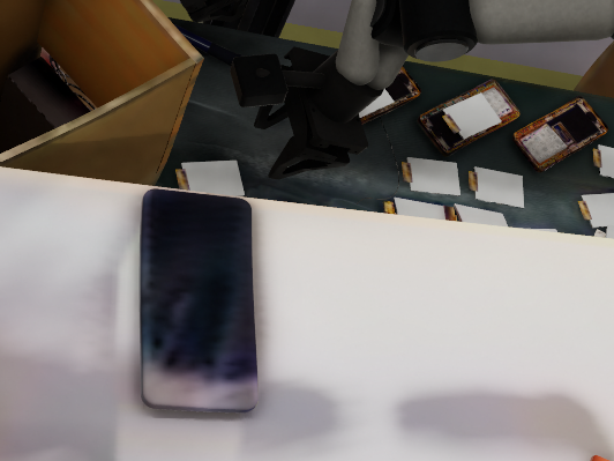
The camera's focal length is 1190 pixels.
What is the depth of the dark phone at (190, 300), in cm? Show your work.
True span ≈ 6.8 cm
Opposite edges: (139, 302), (253, 299)
Span in pixels = √((253 − 139)² + (302 − 299)²) = 114 px
Depth = focal length × true span ÷ span in pixels = 1190 × 6.8 ÷ 114 = 71.0 cm
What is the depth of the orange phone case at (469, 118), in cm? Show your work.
True span ≈ 5.5 cm
Opposite edges: (457, 96), (480, 137)
Span in pixels = √((480 − 457)² + (137 − 96)²) = 47 px
Depth = focal length × true span ÷ span in pixels = 1190 × 5.5 ÷ 47 = 139.3 cm
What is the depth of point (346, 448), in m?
0.71
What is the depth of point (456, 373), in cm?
75.3
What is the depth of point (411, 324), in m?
0.76
